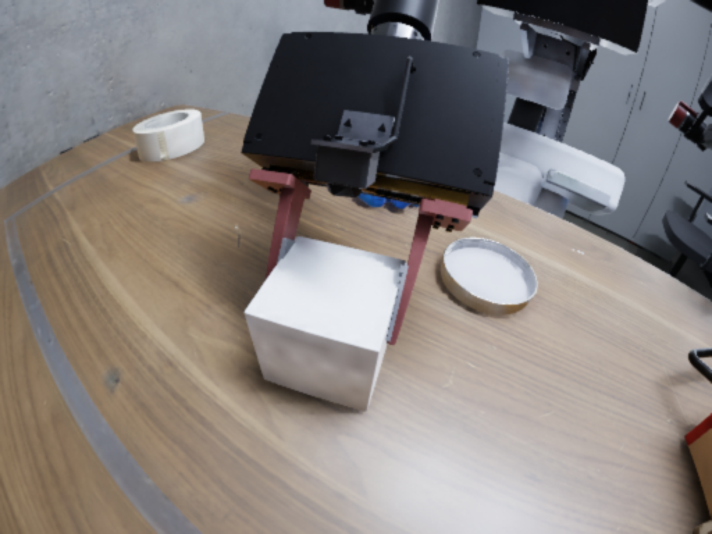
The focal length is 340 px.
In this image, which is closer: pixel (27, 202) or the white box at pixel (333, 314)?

The white box at pixel (333, 314)

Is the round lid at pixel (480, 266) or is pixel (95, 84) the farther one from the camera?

Pixel (95, 84)

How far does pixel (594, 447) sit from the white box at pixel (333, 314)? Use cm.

19 centimeters

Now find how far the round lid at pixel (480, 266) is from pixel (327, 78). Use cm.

20 centimeters

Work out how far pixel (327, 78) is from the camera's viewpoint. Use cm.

17 centimeters

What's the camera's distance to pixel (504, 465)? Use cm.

16 centimeters

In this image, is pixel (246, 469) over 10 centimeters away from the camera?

Yes

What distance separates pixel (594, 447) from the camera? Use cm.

16 centimeters

